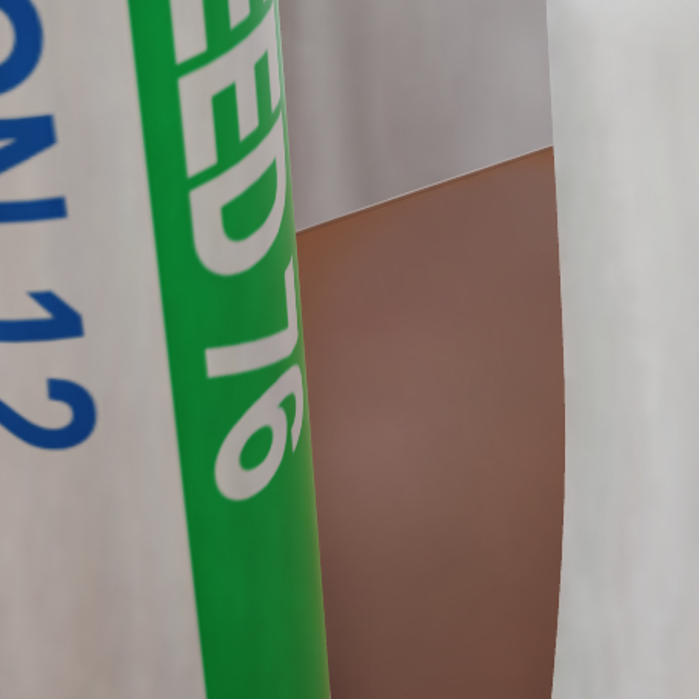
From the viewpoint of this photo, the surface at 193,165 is 0.312 m away.
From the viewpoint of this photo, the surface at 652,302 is 0.289 m away.
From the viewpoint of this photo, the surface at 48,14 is 0.291 m away.
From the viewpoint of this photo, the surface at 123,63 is 0.298 m away.
